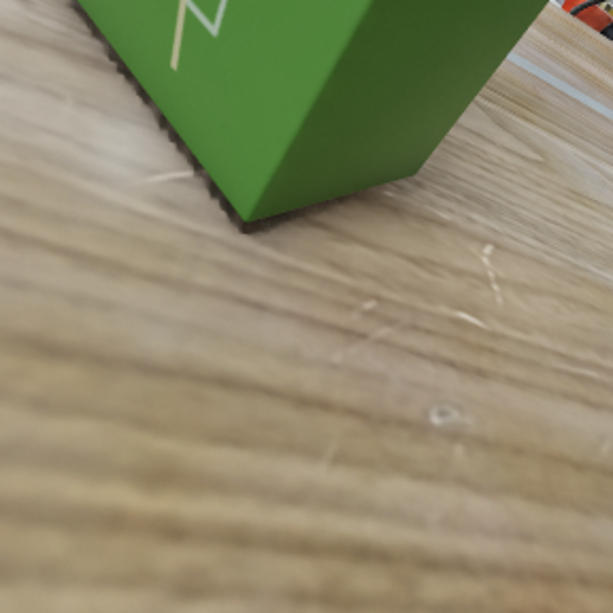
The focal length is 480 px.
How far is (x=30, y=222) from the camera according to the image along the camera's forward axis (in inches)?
3.02

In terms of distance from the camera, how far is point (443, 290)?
0.337ft

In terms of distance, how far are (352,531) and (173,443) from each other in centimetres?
2.6

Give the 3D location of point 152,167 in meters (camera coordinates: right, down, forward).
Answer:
(-0.027, -0.027, 0.090)

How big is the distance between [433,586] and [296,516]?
21mm

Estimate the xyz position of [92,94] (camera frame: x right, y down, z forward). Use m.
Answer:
(-0.040, -0.042, 0.094)

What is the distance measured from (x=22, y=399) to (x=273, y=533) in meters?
0.033

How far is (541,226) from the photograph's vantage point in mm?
135

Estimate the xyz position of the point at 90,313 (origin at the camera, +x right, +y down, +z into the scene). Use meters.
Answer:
(-0.028, -0.001, 0.073)

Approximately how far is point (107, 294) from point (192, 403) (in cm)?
2.0

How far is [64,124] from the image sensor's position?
0.088 metres

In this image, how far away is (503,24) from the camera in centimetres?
7.9

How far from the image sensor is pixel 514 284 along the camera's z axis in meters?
0.114

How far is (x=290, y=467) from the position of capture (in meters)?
0.073

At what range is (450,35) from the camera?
0.071m

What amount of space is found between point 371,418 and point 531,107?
17.9 centimetres

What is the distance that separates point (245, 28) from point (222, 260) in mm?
38

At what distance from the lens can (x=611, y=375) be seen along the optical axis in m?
0.110
